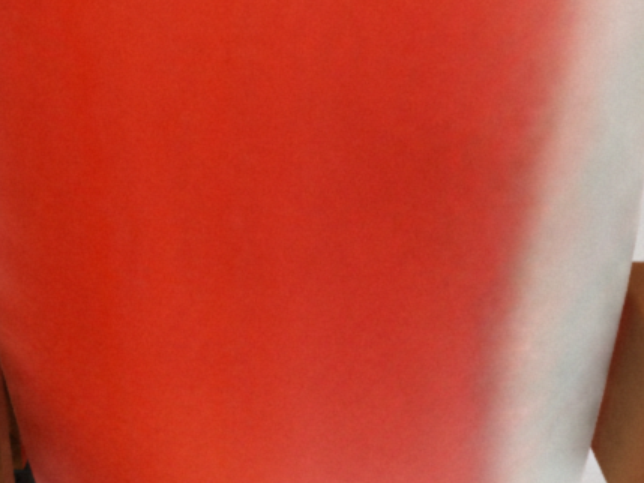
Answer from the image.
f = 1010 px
Operator: Check whether the distance from the camera to the spot at pixel (9, 470) is below 6 inches.
A. Yes
B. No
Robot: A.
Operator: Estimate the distance between the camera and the spot at pixel (89, 212).
A. 6.1 inches
B. 1.9 inches
C. 1.0 inches
D. 3.4 inches
Robot: B.
Operator: How far is the spot at pixel (562, 404) away from the spot at pixel (9, 470)?
A. 2.4 inches
B. 1.4 inches
Robot: B.
